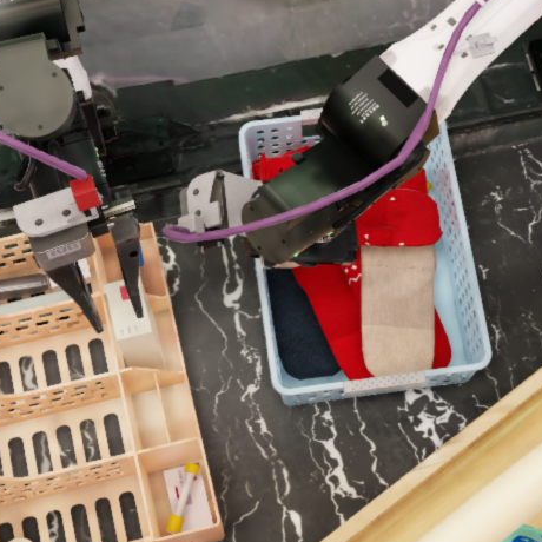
Prompt: What depth would a depth sensor at the camera report for the red sock at (x=442, y=336)? Report lengths in cm.
Response: roughly 129 centimeters

Prompt: what depth is the orange plastic organizer at (x=144, y=427) at
Report lengths in cm.
Response: roughly 127 centimeters

Prompt: How long would a straight line from point (x=285, y=55) to the orange plastic organizer at (x=144, y=427) be? Report lengths in cm.
Response: roughly 45 centimeters

